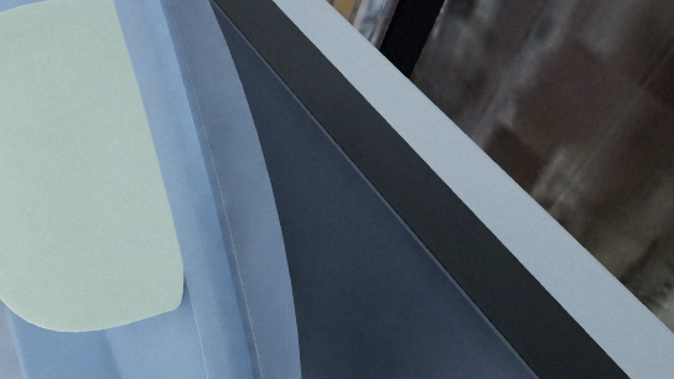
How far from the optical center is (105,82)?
0.13 meters

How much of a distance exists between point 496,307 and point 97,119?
104 mm

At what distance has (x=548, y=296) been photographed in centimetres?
18.2

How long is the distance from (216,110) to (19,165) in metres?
0.07

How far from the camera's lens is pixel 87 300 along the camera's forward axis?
0.14 meters

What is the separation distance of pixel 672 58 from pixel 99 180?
918 mm

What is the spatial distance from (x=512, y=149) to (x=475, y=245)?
3.220ft

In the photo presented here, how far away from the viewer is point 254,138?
0.346 feet

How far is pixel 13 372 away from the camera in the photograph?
0.49 metres

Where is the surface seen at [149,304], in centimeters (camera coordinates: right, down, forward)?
(-4.1, 2.5, 14.9)

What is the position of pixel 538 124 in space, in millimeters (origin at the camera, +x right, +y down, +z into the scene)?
(307, -100, 1086)

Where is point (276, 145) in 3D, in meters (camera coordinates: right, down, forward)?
(-0.020, -0.014, 0.227)

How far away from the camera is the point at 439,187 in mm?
201

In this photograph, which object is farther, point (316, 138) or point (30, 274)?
point (316, 138)

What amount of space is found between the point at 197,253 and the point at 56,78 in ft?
0.28

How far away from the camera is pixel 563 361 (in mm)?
168

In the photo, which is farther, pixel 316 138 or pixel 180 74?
pixel 316 138

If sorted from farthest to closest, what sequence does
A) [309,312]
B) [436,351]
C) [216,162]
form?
[309,312], [436,351], [216,162]

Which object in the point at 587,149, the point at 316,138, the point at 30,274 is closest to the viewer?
the point at 30,274

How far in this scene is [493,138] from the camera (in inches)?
45.65

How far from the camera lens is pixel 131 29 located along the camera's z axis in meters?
0.06

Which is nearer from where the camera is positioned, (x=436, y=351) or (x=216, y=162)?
(x=216, y=162)
